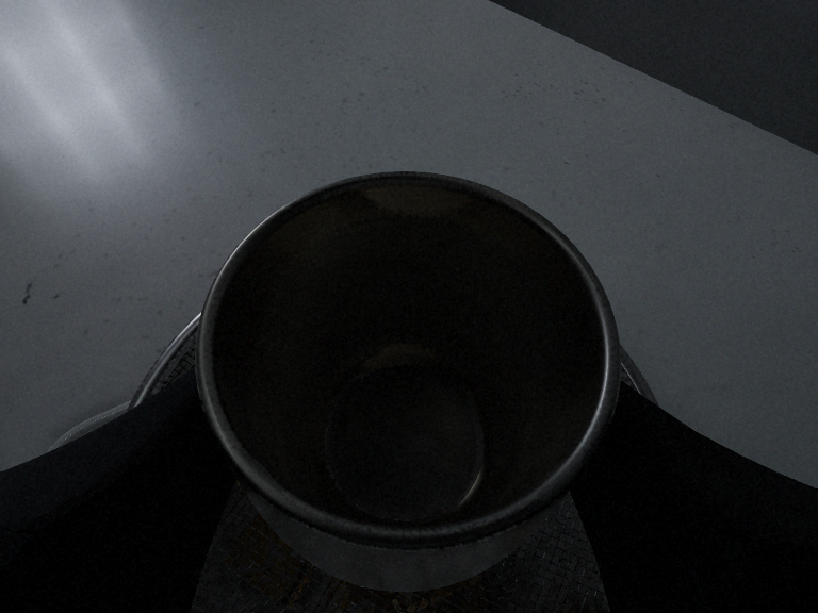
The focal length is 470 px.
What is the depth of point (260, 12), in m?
0.426
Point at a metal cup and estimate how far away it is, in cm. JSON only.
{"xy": [495, 368], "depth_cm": 13.2}
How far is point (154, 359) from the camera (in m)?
0.242
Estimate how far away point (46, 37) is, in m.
0.400
